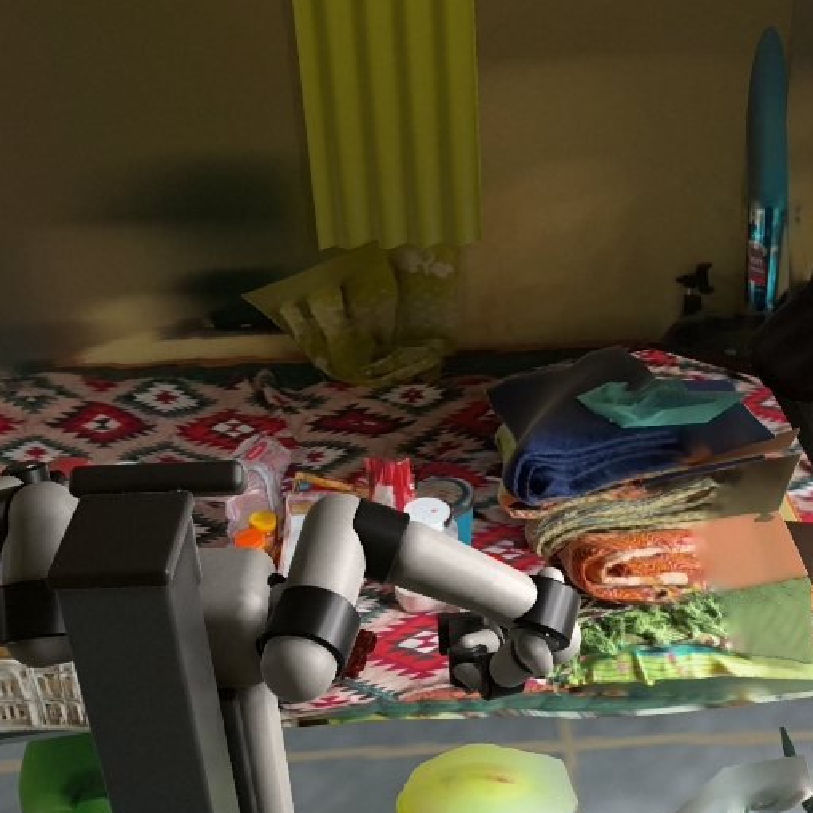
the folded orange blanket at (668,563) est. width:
0.12 m
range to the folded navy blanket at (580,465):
2.08 m
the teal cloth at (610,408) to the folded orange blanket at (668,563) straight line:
0.31 m
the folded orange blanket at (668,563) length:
0.37 m
